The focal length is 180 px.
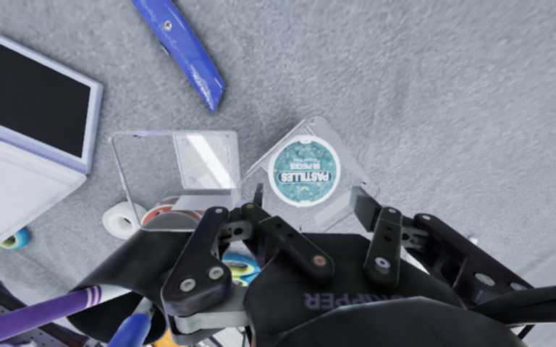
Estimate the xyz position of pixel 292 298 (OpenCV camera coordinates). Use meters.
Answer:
(0.005, 0.044, 0.064)

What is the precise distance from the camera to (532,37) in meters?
0.190

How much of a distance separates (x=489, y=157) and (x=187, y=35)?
0.389 m

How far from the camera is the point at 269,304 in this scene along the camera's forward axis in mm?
62

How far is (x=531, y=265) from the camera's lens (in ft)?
1.010

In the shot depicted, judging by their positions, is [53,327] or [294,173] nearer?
[294,173]

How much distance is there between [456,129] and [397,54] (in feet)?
0.404

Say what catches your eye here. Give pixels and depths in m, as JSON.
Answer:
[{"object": "blue box cutter", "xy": [158, 11], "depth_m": 0.169}]

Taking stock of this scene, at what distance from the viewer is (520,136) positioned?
0.750ft

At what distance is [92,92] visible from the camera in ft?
0.659

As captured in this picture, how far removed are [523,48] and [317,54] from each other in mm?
220

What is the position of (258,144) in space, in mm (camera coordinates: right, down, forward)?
(-25, -37, 231)

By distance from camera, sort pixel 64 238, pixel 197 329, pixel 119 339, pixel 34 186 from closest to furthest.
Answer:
pixel 197 329
pixel 119 339
pixel 34 186
pixel 64 238

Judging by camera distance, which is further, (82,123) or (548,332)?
(548,332)

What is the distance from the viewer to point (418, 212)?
26.9 cm

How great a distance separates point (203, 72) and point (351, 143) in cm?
19.0

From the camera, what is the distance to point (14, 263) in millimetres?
294

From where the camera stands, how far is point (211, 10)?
0.591 ft
